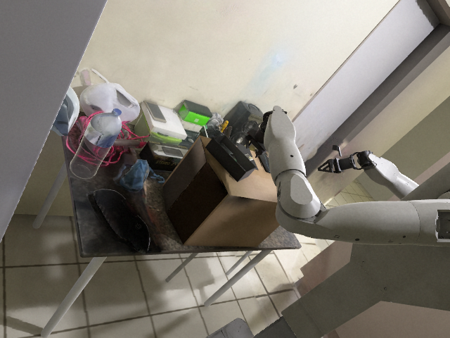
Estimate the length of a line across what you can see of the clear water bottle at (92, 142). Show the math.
Actual size ≈ 9.6 cm
Edges: (82, 137), (108, 150)
Size in pixels = √((108 - 82)² + (150 - 137)²) = 29 px
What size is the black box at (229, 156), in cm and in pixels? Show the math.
Actual size ≈ 19.4 cm
Edges: (212, 138), (248, 176)
Size in pixels = √((248 - 212)² + (176 - 138)²) = 52 px
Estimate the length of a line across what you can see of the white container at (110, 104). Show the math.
Actual size ≈ 22.7 cm
Edges: (85, 89), (134, 119)
Size in pixels = √((134 - 85)² + (119 - 89)²) = 57 px
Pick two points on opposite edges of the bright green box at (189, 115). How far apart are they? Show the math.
Actual size ≈ 15.7 cm
Edges: (179, 110), (205, 124)
Size in pixels = √((205 - 179)² + (124 - 110)²) = 30 px
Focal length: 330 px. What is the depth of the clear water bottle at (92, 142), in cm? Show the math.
Distance = focal length × actual size / size in pixels = 330 × 9.6 / 29 = 109.2 cm
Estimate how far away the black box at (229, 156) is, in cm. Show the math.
Distance = focal length × actual size / size in pixels = 330 × 19.4 / 52 = 123.1 cm
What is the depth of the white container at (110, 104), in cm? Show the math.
Distance = focal length × actual size / size in pixels = 330 × 22.7 / 57 = 131.4 cm
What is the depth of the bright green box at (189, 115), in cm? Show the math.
Distance = focal length × actual size / size in pixels = 330 × 15.7 / 30 = 172.7 cm
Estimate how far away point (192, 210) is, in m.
1.246
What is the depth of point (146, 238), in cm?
115.3
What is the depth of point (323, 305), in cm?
125.4
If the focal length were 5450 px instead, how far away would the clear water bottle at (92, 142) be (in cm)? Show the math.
Distance = focal length × actual size / size in pixels = 5450 × 9.6 / 29 = 1804.1 cm
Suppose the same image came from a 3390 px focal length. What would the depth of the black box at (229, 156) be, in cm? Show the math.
Distance = focal length × actual size / size in pixels = 3390 × 19.4 / 52 = 1264.7 cm
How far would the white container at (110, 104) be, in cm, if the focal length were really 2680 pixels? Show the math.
Distance = focal length × actual size / size in pixels = 2680 × 22.7 / 57 = 1067.3 cm
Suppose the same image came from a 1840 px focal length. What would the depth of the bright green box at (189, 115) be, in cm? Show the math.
Distance = focal length × actual size / size in pixels = 1840 × 15.7 / 30 = 962.9 cm
